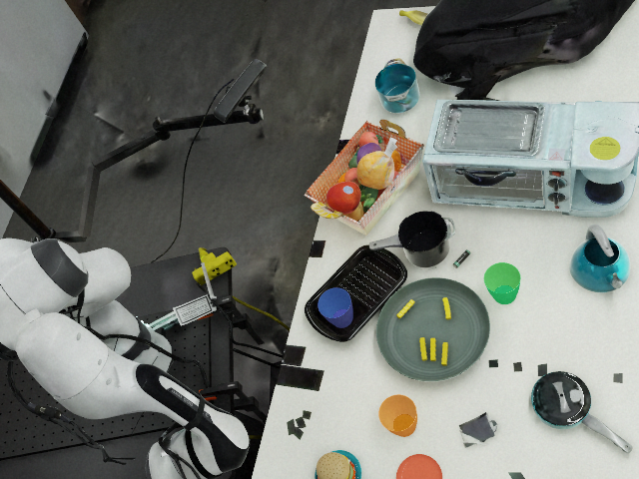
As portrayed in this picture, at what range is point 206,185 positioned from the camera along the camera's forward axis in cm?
315.9

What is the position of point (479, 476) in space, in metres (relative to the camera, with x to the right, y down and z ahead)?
(0.318, 0.471, 1.491)

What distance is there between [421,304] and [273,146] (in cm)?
161.2

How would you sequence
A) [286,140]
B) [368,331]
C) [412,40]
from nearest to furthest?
[368,331] → [412,40] → [286,140]

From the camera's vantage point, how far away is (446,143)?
67.13 inches

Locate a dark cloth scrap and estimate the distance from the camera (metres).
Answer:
[470, 430], 1.539 metres

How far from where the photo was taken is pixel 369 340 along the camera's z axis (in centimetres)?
171.5

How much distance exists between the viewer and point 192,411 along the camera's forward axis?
3.985ft

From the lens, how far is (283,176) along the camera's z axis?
3.069 meters

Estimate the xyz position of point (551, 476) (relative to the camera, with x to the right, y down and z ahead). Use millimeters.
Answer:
(450, 459, 1455)

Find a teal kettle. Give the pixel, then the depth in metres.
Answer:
(597, 261), 1.662 metres

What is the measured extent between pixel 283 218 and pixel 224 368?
1255 mm

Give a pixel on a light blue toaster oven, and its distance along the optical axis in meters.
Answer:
(570,149), 1.600 meters

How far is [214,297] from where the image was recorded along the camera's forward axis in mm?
1807

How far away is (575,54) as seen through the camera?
75.74 inches

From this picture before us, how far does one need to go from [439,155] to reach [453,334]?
0.402 meters

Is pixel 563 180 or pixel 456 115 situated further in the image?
pixel 456 115

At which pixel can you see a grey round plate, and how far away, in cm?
(472, 332), 164.7 cm

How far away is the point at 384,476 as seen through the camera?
60.71 inches

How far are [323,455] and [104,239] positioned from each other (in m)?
1.913

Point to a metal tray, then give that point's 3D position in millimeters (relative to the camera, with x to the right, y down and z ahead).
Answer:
[475,132], at (353, -243, 1698)

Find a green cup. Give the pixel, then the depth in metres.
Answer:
[508, 278], 1.674 metres
